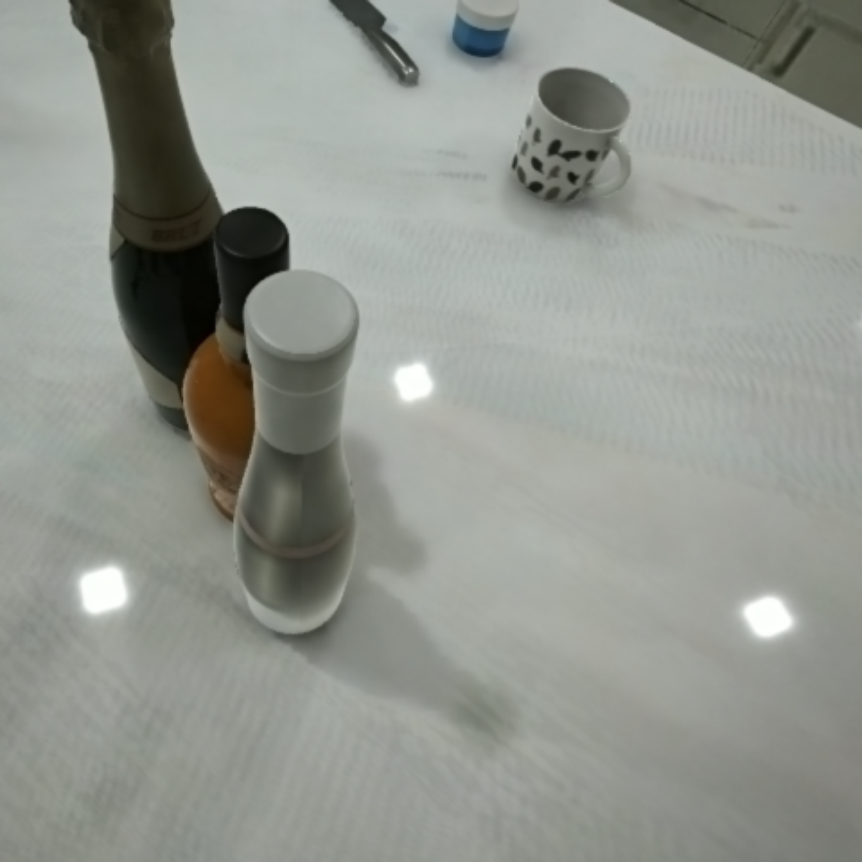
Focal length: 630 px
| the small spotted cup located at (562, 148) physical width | 98 mm |
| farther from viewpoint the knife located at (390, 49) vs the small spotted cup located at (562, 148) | the knife |
